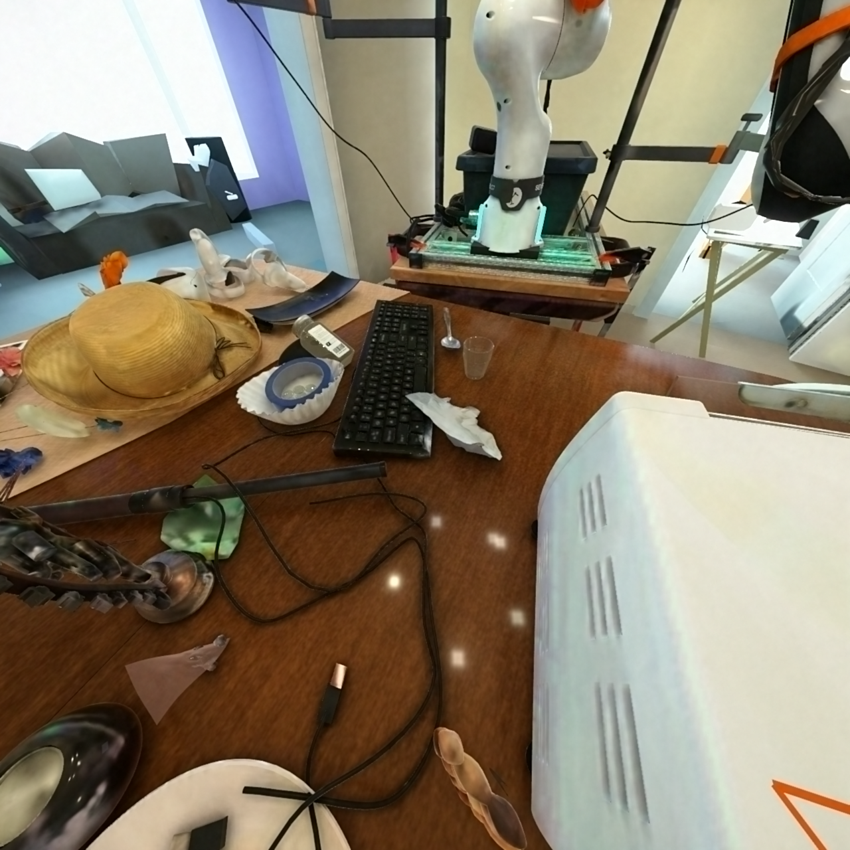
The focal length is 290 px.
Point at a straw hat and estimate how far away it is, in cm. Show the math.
Location: (143, 331)
Edges: (108, 288), (171, 414)
Size in the image = √((171 - 108)² + (414 - 288)²) = 141 px
True size ≈ 21.3 cm
Distance = focal length × true size / size in the image = 290 × 21.3 / 141 = 43.8 cm
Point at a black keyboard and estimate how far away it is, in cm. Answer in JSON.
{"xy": [382, 422], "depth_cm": 42.6}
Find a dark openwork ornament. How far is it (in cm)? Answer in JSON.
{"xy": [176, 588], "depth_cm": 27.8}
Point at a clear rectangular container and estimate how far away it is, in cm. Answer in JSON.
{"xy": [313, 343], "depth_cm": 51.2}
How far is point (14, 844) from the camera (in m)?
0.163
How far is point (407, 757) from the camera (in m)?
0.221
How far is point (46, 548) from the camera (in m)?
0.180
